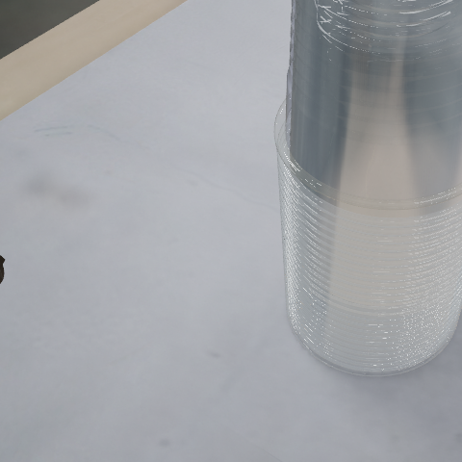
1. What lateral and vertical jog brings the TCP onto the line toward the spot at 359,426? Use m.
Right 0.01 meters, down 0.15 meters
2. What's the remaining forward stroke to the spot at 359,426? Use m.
0.12 meters
